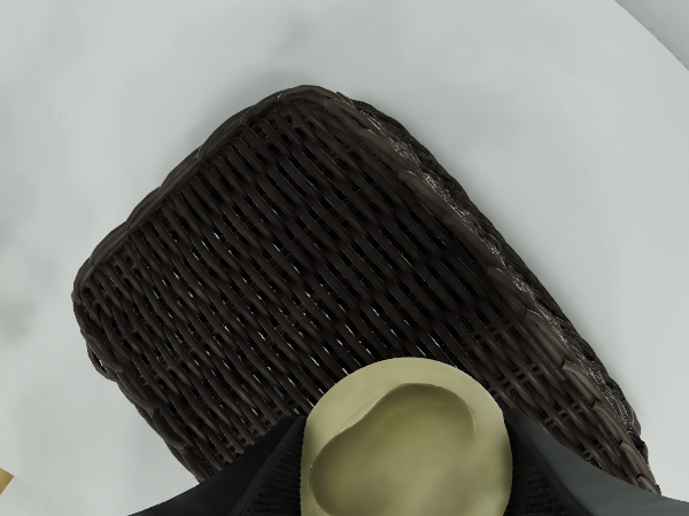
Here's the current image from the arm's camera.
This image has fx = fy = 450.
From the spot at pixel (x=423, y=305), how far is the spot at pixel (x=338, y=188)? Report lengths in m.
0.05 metres
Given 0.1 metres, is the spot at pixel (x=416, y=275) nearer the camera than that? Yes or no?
No
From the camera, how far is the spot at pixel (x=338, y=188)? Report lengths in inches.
6 inches
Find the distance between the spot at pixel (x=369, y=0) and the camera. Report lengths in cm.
27 centimetres
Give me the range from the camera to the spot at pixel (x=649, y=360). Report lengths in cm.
23 centimetres
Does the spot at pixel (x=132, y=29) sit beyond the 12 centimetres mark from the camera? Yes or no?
Yes
